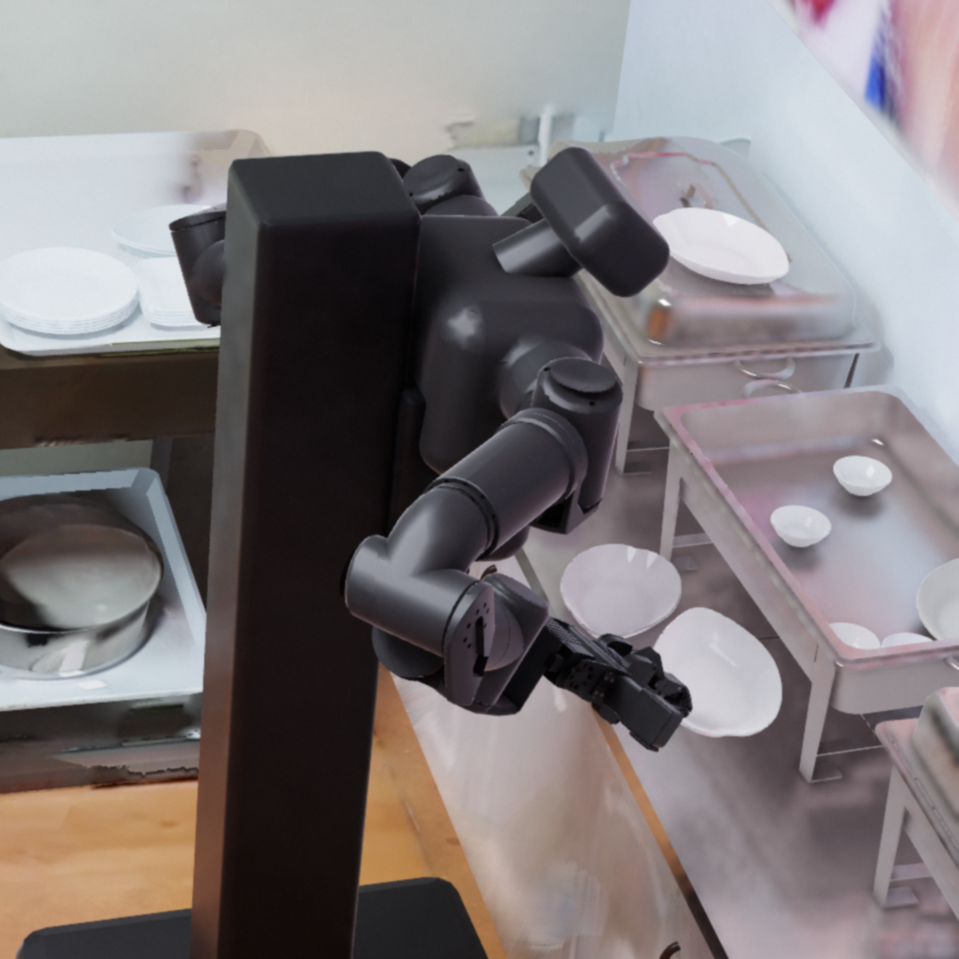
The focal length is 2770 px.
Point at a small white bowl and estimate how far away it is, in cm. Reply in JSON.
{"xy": [867, 481], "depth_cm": 336.7}
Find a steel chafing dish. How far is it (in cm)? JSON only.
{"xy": [916, 815], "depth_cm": 280.9}
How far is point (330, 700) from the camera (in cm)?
299.1
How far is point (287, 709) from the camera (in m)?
2.981
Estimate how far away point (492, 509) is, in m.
2.499
